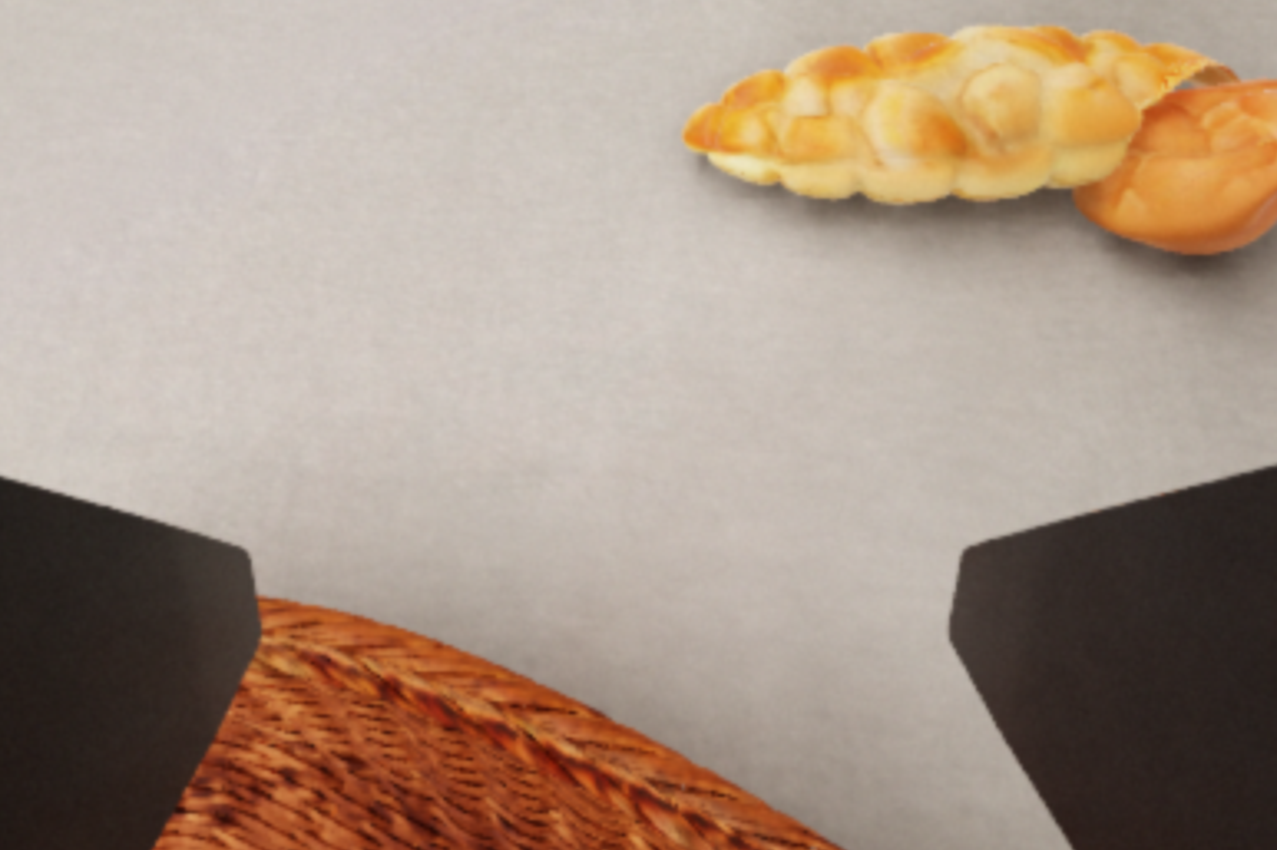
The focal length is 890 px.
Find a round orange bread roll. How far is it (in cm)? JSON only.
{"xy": [1189, 140], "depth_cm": 30.4}
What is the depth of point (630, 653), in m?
0.259
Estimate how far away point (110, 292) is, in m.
0.311
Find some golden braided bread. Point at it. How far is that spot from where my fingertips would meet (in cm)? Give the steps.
Where the fingertips would meet: pixel (605, 588), depth ≈ 9.4 cm
Golden braided bread: pixel (838, 143), depth ≈ 30.4 cm
Ahead = object depth - fingertip depth = 30.4 - 9.4 = 21.0 cm
Right of the fingertips ≈ 8.5 cm
Down from the fingertips ≈ -8.8 cm
Straight-line distance = √(ahead² + right² + down²) = √(21.0² + 8.5² + (-8.8)²) = 24.3 cm
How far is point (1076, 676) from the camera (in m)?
0.072
